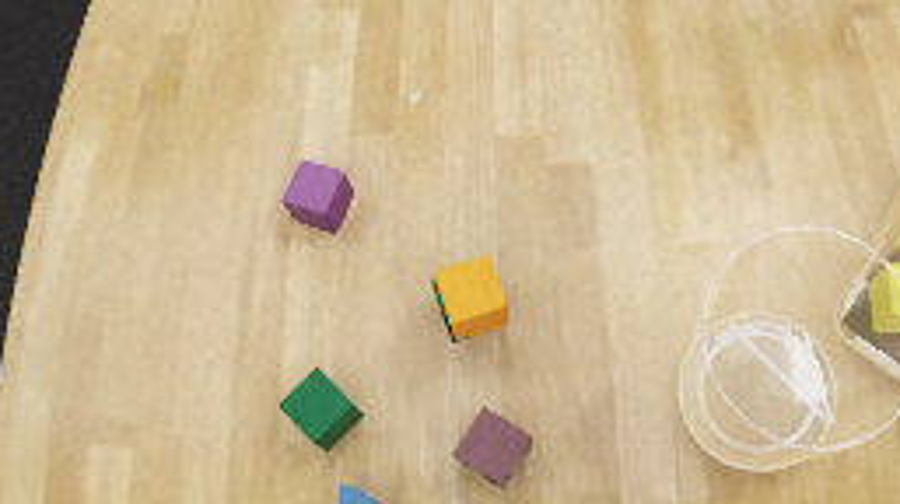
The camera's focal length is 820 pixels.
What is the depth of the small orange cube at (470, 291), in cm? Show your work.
Actual size ≈ 3.2 cm
Endpoints: (462, 262), (483, 331)
Size in the image = √((483 − 462)² + (331 − 262)²) = 72 px
Distance from the camera = focal length × actual size ÷ size in the image = 820 × 3.2 ÷ 72 = 36.4 cm
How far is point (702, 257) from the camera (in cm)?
41.1
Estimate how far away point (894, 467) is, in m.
0.364
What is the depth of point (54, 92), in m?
1.294
